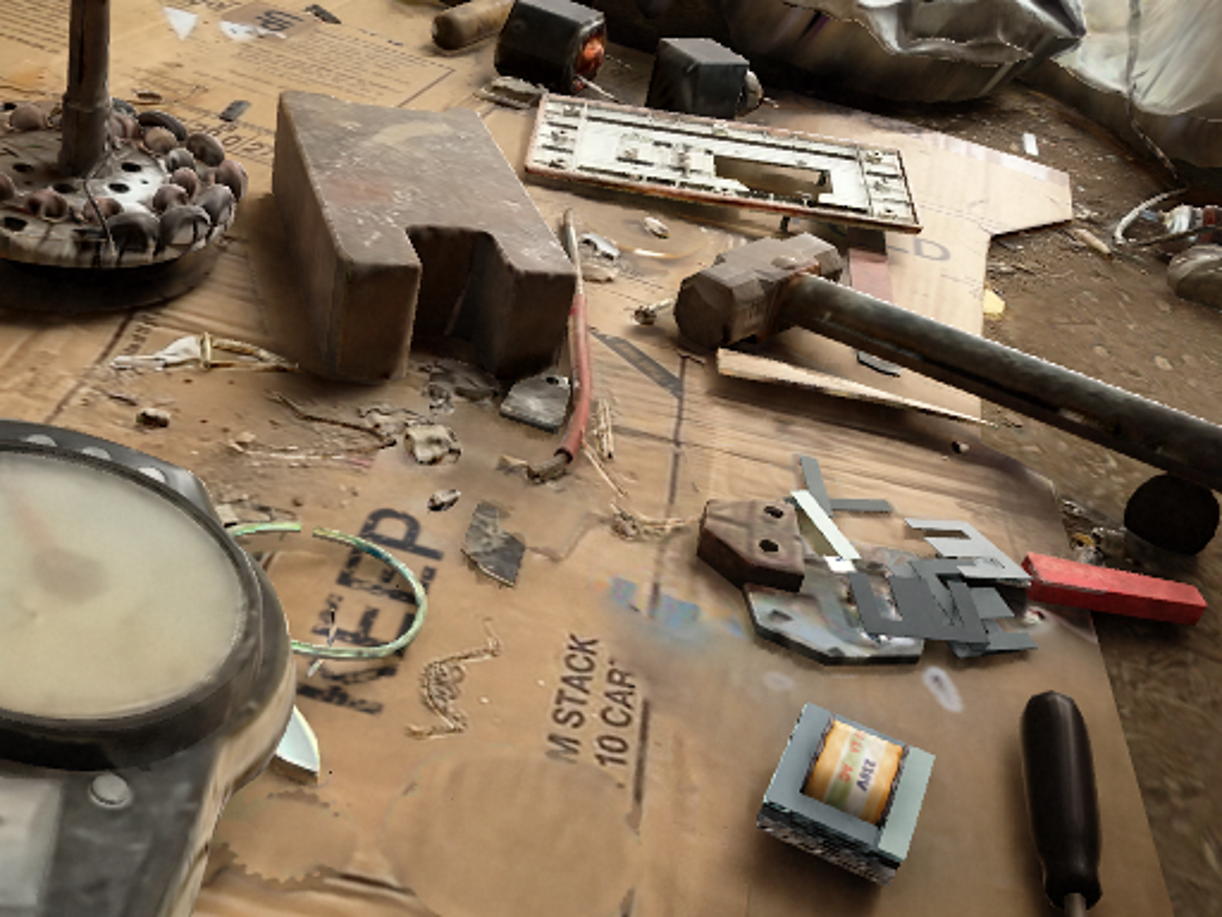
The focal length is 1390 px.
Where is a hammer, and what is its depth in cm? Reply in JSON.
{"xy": [815, 302], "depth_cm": 69.2}
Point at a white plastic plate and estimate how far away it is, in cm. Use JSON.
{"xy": [872, 182], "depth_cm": 88.3}
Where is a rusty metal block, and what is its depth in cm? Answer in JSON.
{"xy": [371, 211], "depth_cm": 60.7}
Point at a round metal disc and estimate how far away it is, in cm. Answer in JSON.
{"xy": [58, 213], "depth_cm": 58.0}
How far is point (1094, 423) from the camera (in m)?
0.63
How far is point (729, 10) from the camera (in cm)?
105.5
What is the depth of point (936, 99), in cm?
114.3
